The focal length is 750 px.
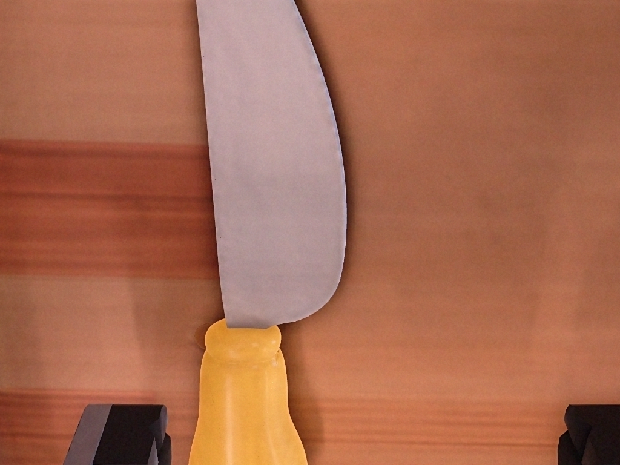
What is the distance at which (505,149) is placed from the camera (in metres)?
0.139

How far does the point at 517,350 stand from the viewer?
16.1 centimetres

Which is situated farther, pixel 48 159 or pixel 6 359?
pixel 6 359

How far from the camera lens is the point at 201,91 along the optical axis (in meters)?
0.133

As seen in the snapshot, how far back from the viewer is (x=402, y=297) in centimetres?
15.4

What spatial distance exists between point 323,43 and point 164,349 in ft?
0.242

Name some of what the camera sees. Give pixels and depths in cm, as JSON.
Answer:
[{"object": "toy knife", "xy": [261, 252], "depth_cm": 14.0}]

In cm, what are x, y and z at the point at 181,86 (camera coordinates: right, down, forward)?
(-2.3, -2.6, 13.2)

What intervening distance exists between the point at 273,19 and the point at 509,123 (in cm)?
4.7

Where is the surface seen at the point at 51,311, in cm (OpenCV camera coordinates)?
(-5.4, 1.6, 15.5)

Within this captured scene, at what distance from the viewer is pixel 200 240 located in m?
0.147

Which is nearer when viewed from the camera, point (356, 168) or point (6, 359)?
point (356, 168)

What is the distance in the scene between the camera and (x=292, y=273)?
141 mm

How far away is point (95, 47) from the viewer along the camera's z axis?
0.129 meters

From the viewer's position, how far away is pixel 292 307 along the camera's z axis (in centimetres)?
14.4

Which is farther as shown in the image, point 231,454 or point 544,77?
point 231,454
